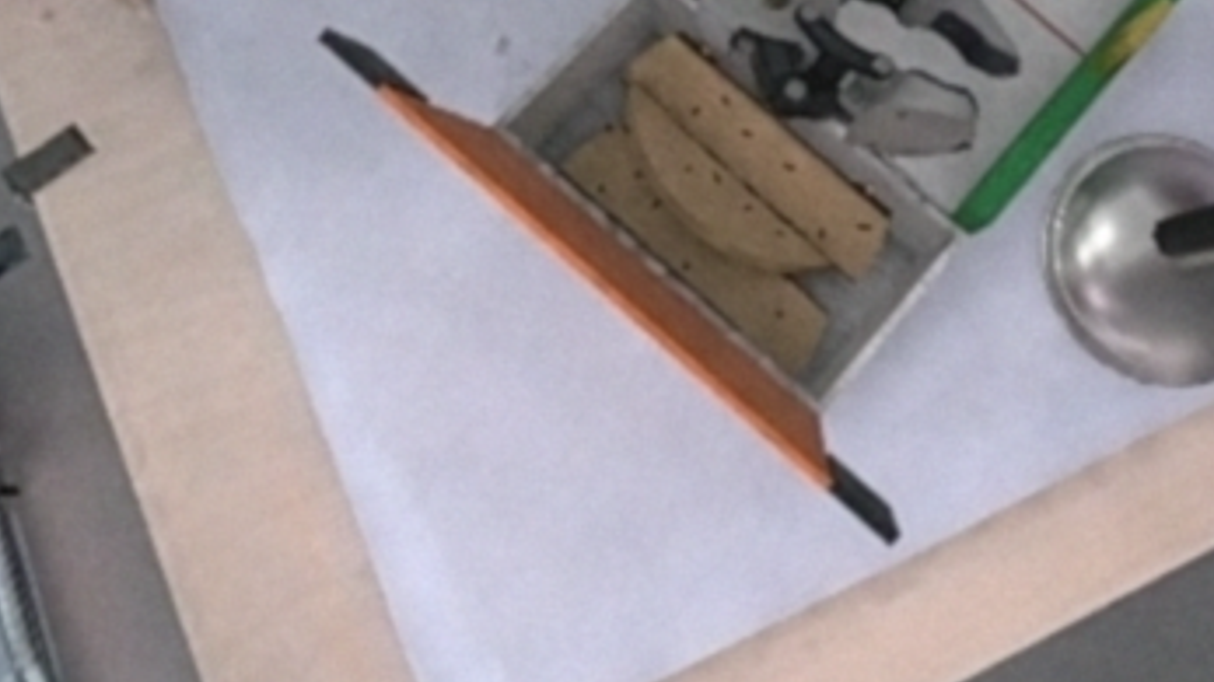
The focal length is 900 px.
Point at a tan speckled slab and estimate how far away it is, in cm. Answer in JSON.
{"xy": [732, 138], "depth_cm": 48.3}
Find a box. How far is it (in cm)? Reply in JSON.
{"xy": [551, 120], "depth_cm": 48.7}
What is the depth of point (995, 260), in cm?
51.9
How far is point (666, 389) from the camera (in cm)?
48.9
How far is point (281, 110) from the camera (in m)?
0.495
